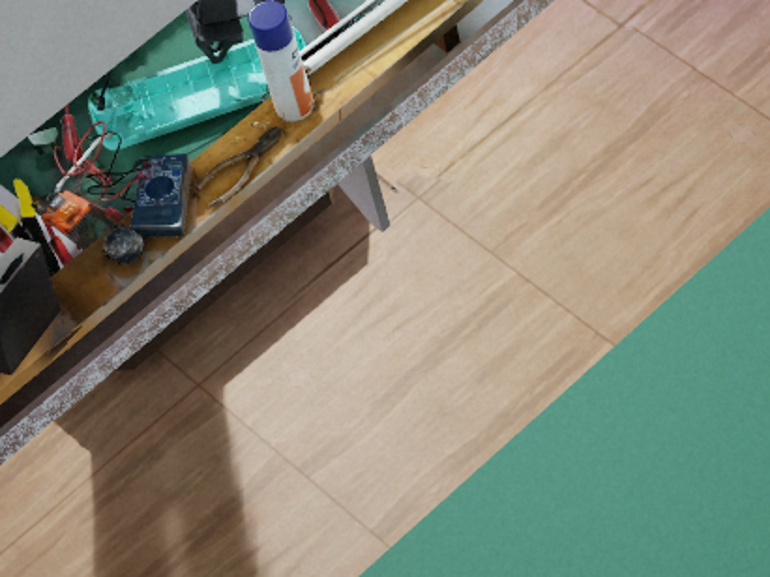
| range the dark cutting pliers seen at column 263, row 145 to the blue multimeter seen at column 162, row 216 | 0.2 metres |
